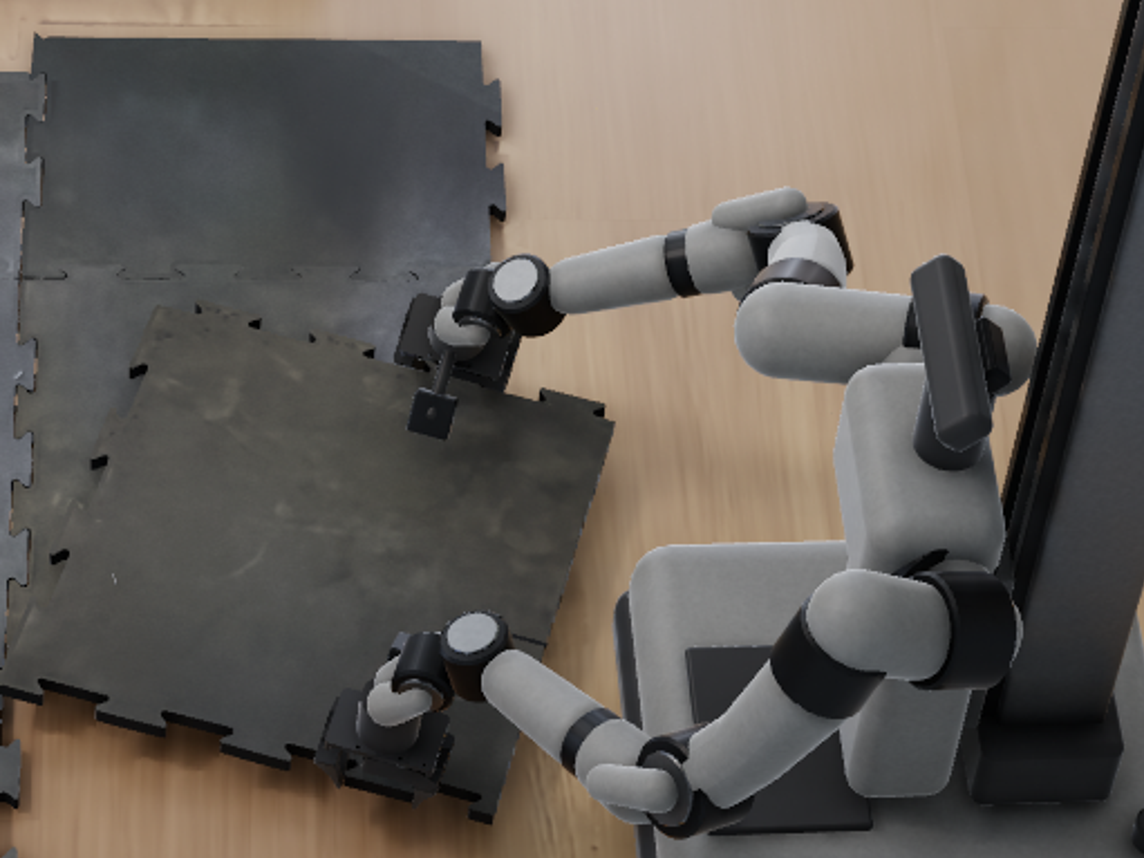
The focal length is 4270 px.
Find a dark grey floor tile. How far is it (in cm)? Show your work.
Location: (180, 146)
Edges: (26, 155), (485, 155)
Apparent span = 485 − 26 = 459 px
Physical span ≈ 47.8 cm
Depth = focal length × physical span / apparent span = 4270 × 47.8 / 459 = 444.7 cm
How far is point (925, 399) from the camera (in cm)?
346.8
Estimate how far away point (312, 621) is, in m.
4.038
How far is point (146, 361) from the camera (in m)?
4.218
